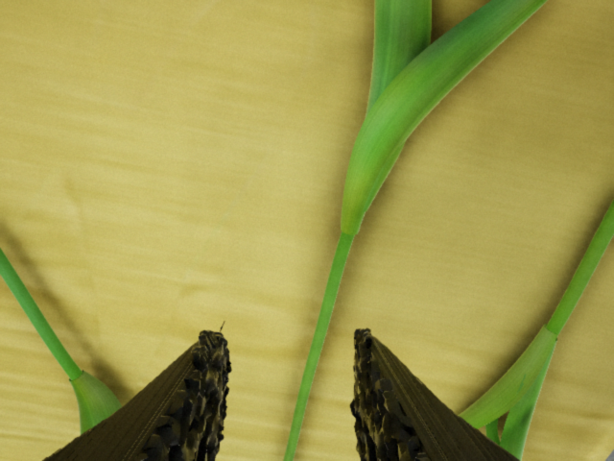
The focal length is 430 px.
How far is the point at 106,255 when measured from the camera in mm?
173

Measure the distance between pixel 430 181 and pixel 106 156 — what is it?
0.385 ft

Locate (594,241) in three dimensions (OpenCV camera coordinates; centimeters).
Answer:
(10.5, 0.4, 15.8)

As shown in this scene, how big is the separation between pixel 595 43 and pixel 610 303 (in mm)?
104

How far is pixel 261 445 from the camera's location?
0.720ft

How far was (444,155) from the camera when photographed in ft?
0.498

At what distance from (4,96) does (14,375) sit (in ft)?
0.429

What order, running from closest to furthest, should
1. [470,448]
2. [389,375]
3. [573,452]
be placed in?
[470,448], [389,375], [573,452]

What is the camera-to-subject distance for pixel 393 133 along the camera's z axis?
5.02 inches

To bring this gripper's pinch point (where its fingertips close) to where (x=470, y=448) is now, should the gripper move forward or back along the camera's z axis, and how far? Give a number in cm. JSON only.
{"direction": "back", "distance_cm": 4.6}

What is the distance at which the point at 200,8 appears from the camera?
13.4cm

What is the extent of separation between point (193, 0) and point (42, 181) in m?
0.086

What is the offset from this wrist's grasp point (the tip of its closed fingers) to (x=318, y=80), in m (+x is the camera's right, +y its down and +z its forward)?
(0.008, -0.078, 0.043)

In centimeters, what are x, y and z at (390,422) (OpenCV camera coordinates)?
(1.3, 2.9, 6.6)

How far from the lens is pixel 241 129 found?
0.150 meters

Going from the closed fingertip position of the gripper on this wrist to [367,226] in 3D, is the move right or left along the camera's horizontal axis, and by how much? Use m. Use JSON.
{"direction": "right", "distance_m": 0.027}

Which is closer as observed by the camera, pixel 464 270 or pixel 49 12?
pixel 49 12

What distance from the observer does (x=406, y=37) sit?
0.375ft

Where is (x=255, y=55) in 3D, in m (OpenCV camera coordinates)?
(-0.017, -0.056, 0.139)

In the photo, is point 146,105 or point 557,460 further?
point 557,460

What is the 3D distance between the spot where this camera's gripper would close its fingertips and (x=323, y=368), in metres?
0.104

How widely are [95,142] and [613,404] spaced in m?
0.250

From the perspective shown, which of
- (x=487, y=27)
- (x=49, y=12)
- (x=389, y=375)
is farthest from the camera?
(x=49, y=12)

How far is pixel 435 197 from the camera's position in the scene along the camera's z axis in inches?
6.25

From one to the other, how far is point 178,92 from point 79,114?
0.119 ft

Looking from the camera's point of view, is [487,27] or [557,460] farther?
[557,460]

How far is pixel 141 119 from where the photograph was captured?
5.87 inches
